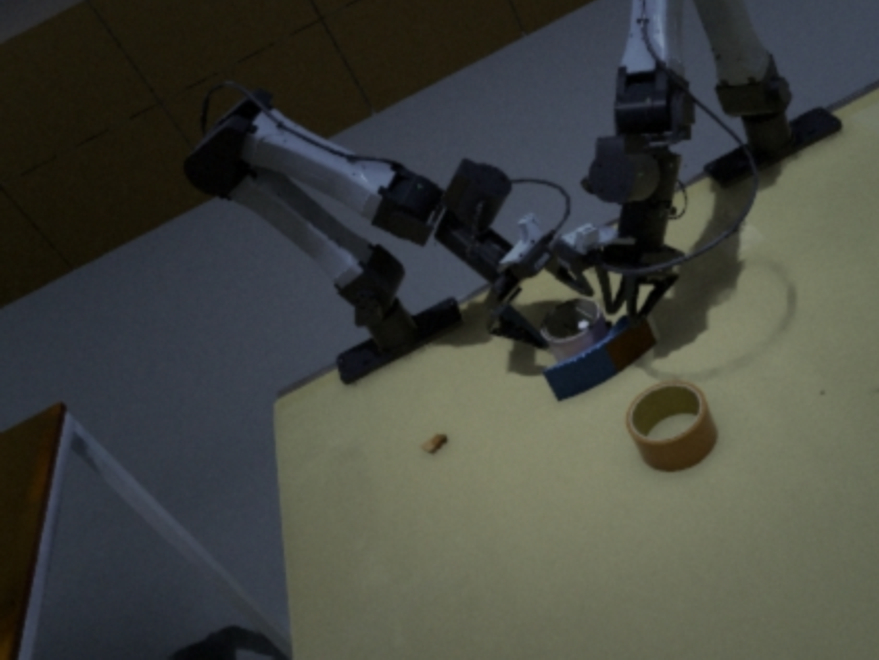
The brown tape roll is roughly 8.7 cm across.
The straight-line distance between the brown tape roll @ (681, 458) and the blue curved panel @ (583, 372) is 19.3 cm.
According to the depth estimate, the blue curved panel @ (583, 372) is 114.7 cm from the camera.
